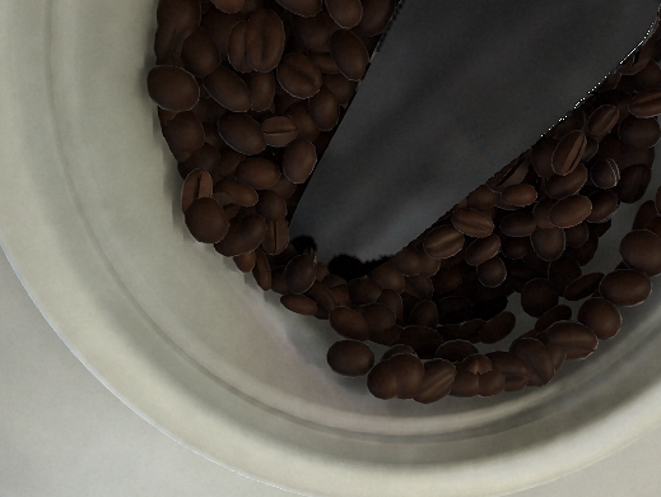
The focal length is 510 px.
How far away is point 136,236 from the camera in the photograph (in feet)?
0.318

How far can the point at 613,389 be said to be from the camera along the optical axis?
0.351ft

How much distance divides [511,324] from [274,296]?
2.27 inches

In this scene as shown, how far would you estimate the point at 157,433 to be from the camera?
14.7 centimetres

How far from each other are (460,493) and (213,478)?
3.25 inches

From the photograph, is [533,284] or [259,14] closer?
[259,14]

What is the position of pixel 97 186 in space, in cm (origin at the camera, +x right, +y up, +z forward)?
(-4.1, 1.1, 9.0)

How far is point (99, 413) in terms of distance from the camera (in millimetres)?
143

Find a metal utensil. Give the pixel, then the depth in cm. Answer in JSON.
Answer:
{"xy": [480, 73], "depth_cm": 10.7}

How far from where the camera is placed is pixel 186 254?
11.0cm

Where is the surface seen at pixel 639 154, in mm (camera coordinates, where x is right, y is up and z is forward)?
(70, 21, 117)

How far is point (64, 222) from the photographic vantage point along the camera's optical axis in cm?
8.3

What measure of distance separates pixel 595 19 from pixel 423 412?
87mm

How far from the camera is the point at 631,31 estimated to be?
0.338 ft

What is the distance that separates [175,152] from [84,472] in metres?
0.101

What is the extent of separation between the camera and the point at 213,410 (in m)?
0.092

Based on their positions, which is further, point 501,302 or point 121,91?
point 501,302
